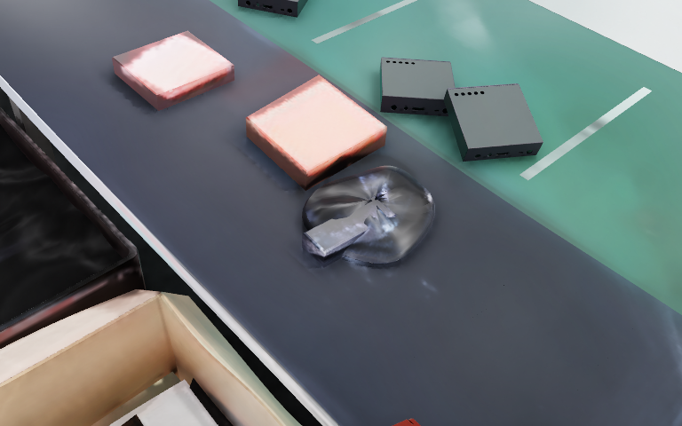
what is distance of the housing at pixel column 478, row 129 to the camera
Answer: about 94.5 cm
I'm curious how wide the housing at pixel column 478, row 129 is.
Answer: about 11.2 cm
